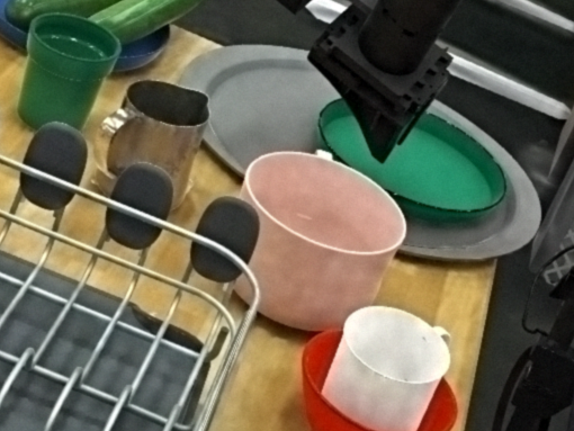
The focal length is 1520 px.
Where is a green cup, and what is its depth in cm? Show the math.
Pixel: (64, 97)
Edge pixels: (24, 67), (104, 80)
Apparent size = √((104 - 24)² + (80 - 67)²) = 81 px
True size ≈ 6.5 cm
Distance from the camera = focal length × true size / apparent size = 1520 × 6.5 / 81 = 122.0 cm
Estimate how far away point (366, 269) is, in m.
1.091
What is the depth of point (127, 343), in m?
1.000
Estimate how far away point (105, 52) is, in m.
1.261
